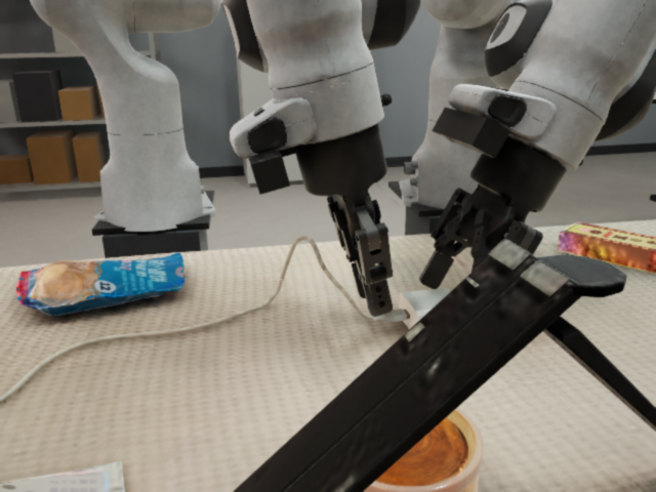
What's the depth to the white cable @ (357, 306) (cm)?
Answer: 54.3 cm
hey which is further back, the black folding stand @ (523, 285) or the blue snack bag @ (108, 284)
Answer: the blue snack bag
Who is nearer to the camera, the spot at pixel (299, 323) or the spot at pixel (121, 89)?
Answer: the spot at pixel (299, 323)
